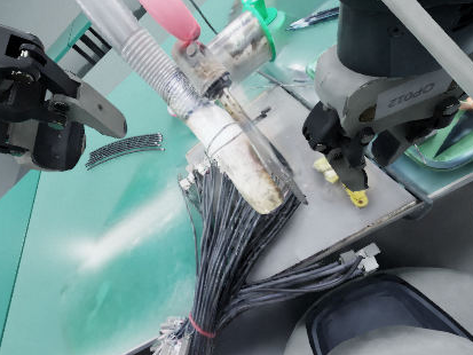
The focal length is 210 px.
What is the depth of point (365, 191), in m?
0.231
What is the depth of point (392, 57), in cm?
9.1
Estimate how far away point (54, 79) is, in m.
0.110
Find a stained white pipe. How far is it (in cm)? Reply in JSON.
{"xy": [261, 197], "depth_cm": 19.2}
